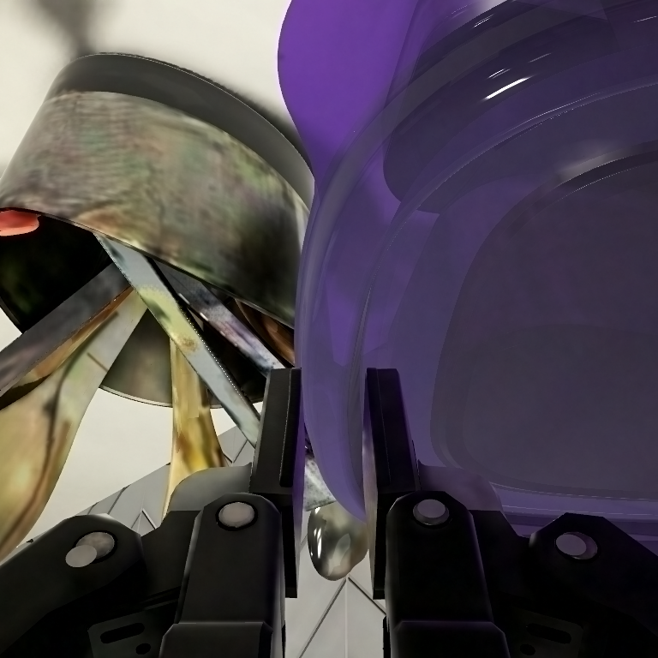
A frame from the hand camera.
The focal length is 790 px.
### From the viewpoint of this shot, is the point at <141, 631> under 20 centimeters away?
Yes

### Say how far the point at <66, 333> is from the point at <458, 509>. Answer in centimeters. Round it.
Approximately 35 centimeters

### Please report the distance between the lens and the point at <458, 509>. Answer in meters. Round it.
Approximately 0.11 meters

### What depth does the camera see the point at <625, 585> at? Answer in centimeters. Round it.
Approximately 10 centimeters

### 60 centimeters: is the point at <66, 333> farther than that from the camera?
No

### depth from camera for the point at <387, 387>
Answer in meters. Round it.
Approximately 0.14 meters

